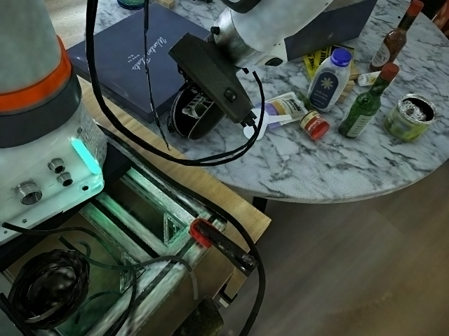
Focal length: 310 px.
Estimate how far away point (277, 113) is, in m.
0.65
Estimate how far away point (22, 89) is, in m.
0.29
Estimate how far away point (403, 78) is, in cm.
80.5
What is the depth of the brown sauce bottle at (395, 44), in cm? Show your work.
Actual size ≈ 4.9 cm
Edge pixels: (385, 37), (402, 48)
Size in pixels = sqrt((402 - 385)^2 + (48 - 37)^2) = 20 px
Depth = focal length * actual size / size in pixels = 310 * 4.9 / 20 = 76.0 cm
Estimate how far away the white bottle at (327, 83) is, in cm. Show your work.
Actual size ≈ 6.7 cm
Edge pixels: (313, 76), (342, 91)
Size in pixels = sqrt((342 - 313)^2 + (91 - 76)^2) = 33 px
Depth = focal length * actual size / size in pixels = 310 * 6.7 / 33 = 62.9 cm
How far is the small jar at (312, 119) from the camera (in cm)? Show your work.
Actual size ≈ 4.3 cm
Edge pixels: (303, 128), (319, 113)
Size in pixels = sqrt((319 - 303)^2 + (128 - 113)^2) = 22 px
Depth = focal length * actual size / size in pixels = 310 * 4.3 / 22 = 60.6 cm
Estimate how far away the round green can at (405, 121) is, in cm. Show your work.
Actual size ≈ 10.7 cm
Edge pixels: (392, 135), (428, 99)
Size in pixels = sqrt((428 - 392)^2 + (135 - 99)^2) = 51 px
Depth = focal length * actual size / size in pixels = 310 * 10.7 / 51 = 65.0 cm
